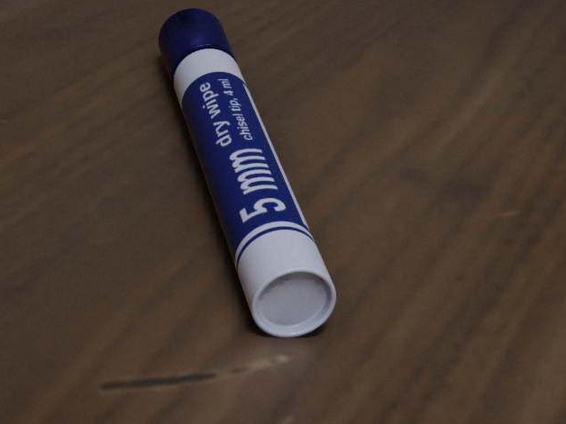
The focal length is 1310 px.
1. In this photo, does the point at (416, 146) lie less than 0.54 m from the point the shot was taken from? (Y/N)
Y
2. Work out how far the point at (360, 373) is from the camera's viewpoint. (in m)
The point at (360, 373) sits about 0.251 m away.
3. Please tell me the depth of the point at (145, 272) as seen from the camera. (in m)
That's 0.265 m.
4. what is distance of the point at (76, 395) to the camera
(in m)
It's about 0.228 m away.
5. Which sits in front relative to the camera, the point at (9, 325) or the point at (478, 157)?
The point at (9, 325), by the look of it.
6. Checking: how far is the point at (156, 108) from my camera right now (m)?
That's 0.326 m.
7. What is the distance between the point at (360, 373) and the point at (145, 272), measured point to point (m)?
Straight line: 0.049 m.
